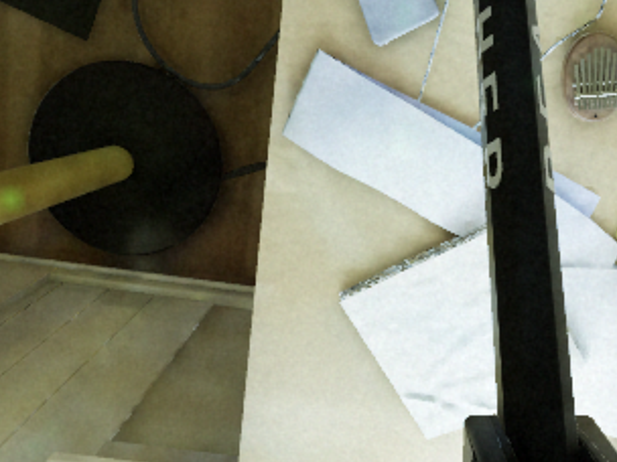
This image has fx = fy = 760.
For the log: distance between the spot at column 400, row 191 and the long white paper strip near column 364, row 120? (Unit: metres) 0.07 m
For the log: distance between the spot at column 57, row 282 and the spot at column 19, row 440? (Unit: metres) 0.59 m
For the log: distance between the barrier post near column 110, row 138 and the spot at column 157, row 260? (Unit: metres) 0.25 m
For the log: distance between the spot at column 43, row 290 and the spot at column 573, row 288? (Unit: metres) 1.03 m
